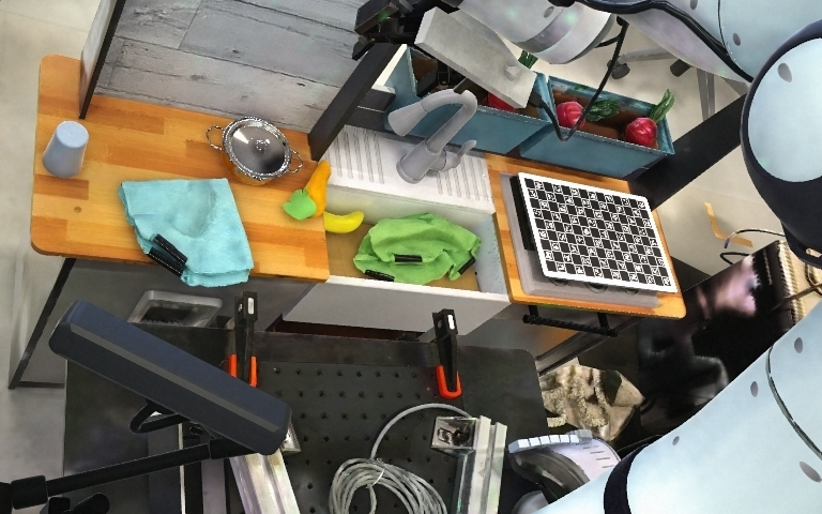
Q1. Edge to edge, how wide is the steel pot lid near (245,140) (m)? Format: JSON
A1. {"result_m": 0.10}

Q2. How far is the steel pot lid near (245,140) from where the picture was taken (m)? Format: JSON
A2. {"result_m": 1.23}

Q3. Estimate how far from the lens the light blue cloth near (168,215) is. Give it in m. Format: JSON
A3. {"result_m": 1.14}

